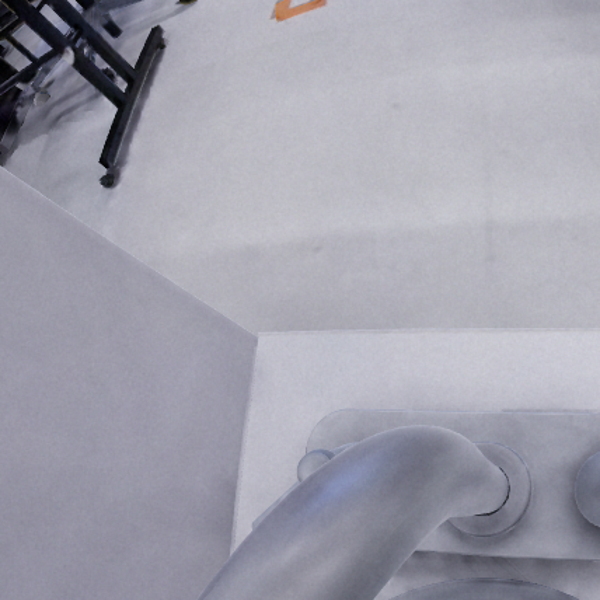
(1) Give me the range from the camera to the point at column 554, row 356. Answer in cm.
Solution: 19.6 cm from the camera.
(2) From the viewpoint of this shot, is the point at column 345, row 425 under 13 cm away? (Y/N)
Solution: N.
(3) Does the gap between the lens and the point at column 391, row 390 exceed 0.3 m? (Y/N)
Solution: N.
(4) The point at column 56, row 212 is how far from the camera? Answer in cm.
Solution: About 15.6 cm.
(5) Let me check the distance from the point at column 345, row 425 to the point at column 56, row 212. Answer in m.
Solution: Straight line: 0.142 m.
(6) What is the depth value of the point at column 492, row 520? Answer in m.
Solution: Depth: 0.162 m.
